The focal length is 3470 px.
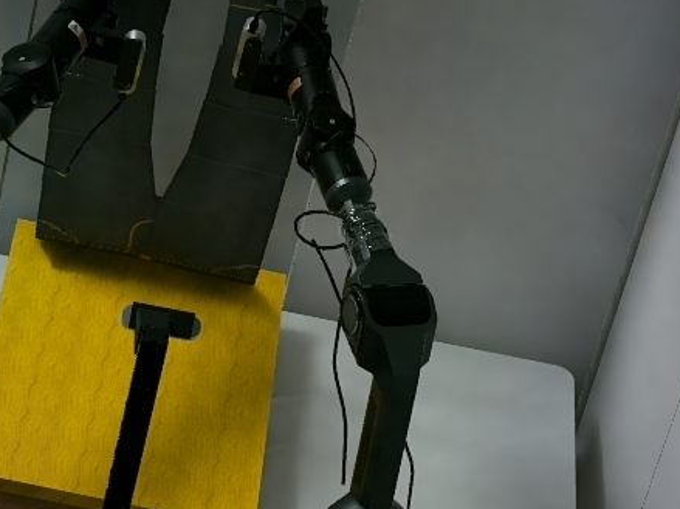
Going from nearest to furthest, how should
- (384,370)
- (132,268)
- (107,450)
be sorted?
(384,370)
(107,450)
(132,268)

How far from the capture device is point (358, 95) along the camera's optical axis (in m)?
4.47

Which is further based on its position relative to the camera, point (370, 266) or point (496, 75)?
point (496, 75)

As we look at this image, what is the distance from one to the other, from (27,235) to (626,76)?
80.4 cm

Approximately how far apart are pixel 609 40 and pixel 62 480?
910mm

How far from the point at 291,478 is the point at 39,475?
37.8 cm

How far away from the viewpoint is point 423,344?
3907mm

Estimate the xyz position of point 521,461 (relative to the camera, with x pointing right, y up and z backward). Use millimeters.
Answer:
(235, -269, -4495)

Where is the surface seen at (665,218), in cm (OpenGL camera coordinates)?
(42.1, 4.6, -449.3)

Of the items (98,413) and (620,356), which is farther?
(620,356)

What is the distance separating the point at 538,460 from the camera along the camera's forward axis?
4.50 meters

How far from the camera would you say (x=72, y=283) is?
4450mm

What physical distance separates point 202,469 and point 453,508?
1.193 feet

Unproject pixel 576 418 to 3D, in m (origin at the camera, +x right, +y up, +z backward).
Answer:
(0.326, -0.226, -4.783)

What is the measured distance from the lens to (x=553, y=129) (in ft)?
14.77

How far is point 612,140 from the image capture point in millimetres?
4515

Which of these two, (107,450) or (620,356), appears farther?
(620,356)

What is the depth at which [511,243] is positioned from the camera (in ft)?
15.12

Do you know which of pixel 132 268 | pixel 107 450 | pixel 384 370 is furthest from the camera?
pixel 132 268

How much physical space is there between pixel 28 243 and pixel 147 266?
0.16m

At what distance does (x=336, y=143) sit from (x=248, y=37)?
171 mm

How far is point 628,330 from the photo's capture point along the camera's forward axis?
4601mm

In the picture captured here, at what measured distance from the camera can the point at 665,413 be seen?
4327 millimetres
